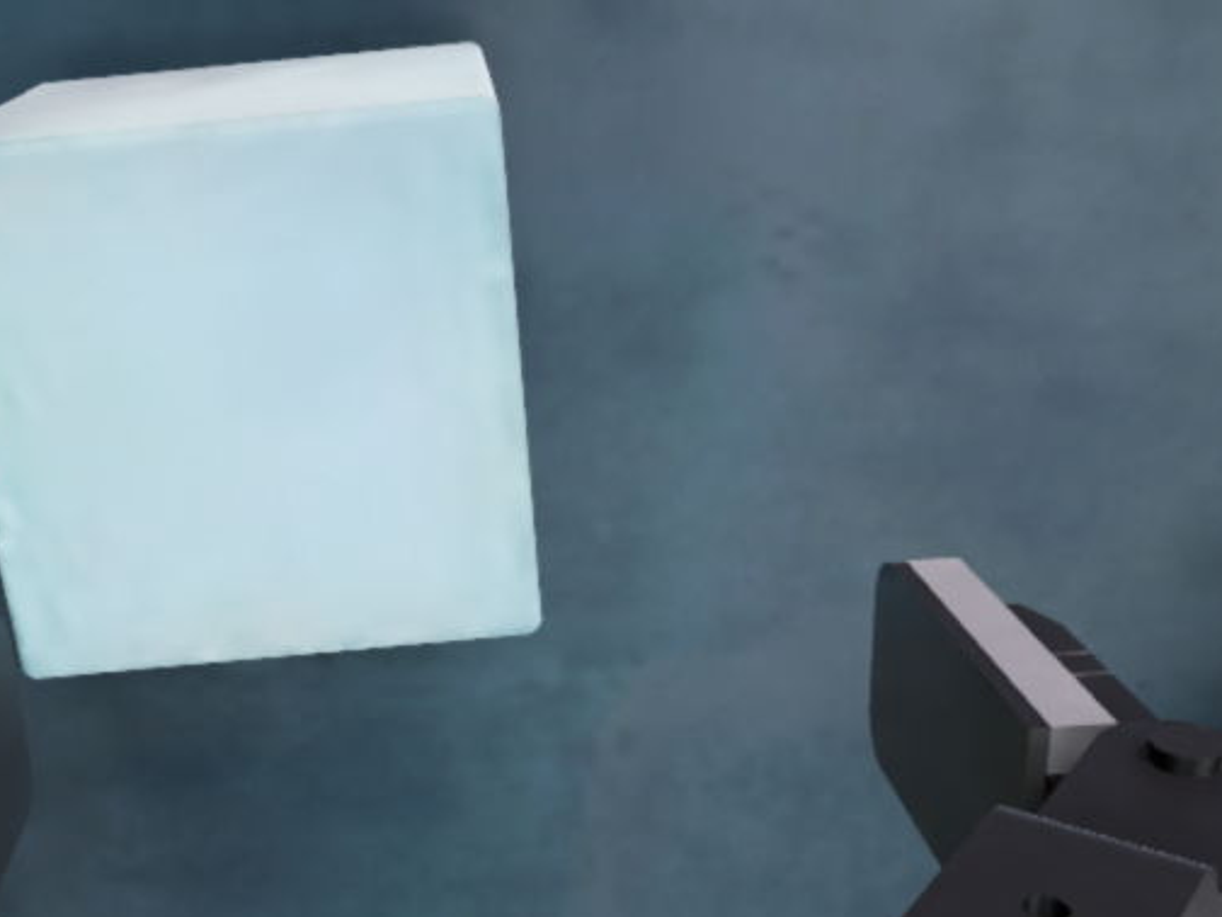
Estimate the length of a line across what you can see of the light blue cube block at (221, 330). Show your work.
Actual span ≈ 8.4 cm
Endpoints: (197, 68), (253, 657)
Span in pixels = √((253 - 197)² + (657 - 68)²) = 592 px
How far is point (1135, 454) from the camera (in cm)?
26.6
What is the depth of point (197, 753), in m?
0.29
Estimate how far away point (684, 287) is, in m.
0.25
